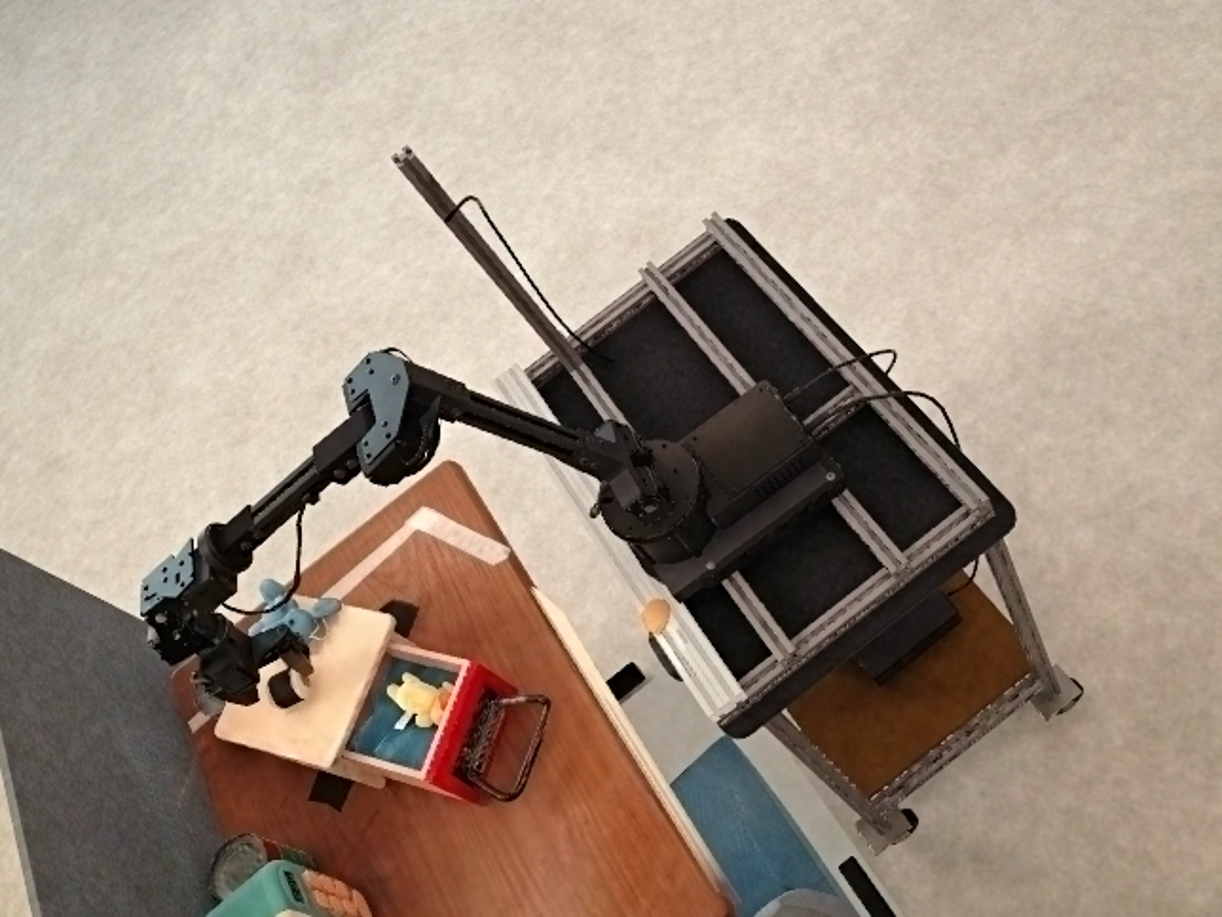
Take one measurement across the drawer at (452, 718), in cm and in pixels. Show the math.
Physical size ~ 12.3 cm
Edges: (426, 789), (474, 662)
Apparent size = sqrt((474 - 426)**2 + (789 - 662)**2) = 136 px
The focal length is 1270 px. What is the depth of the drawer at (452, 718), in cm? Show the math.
Distance from the camera = focal length * physical size / apparent size = 1270 * 12.3 / 136 = 114.9 cm
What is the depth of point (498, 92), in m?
2.749
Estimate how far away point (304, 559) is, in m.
2.273
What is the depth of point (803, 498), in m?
1.190
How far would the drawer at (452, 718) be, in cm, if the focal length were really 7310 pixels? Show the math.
Distance from the camera = focal length * physical size / apparent size = 7310 * 12.3 / 136 = 661.1 cm
